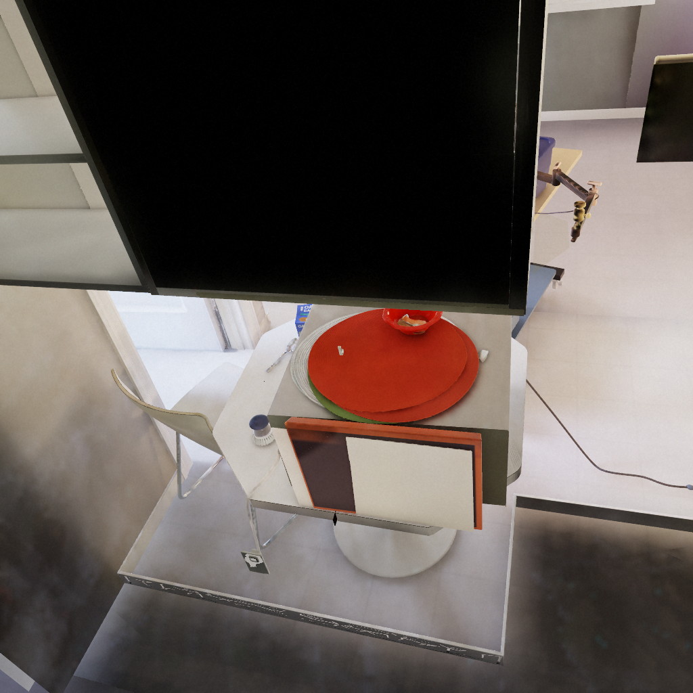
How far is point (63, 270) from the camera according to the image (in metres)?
1.26

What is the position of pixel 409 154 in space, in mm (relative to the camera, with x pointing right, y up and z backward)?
(88, 269, -845)

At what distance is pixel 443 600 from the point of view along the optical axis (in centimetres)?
206.4

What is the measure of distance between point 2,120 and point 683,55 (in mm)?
1353

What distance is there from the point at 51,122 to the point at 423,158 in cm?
75.2

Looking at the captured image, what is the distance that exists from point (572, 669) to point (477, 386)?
1.08 metres

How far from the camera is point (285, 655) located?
2002 mm

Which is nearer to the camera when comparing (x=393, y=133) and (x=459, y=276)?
(x=393, y=133)

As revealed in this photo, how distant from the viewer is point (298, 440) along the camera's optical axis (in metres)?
1.37

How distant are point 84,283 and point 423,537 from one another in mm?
1539

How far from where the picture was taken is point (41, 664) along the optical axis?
191.1 cm

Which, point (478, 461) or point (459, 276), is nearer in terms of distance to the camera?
point (459, 276)

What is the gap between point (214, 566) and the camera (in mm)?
2288

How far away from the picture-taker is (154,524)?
243.2 cm

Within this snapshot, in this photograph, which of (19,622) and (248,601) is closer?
(19,622)

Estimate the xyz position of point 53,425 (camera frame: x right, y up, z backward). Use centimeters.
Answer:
(-91.7, -24.6, -188.6)

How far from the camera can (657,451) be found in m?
2.39
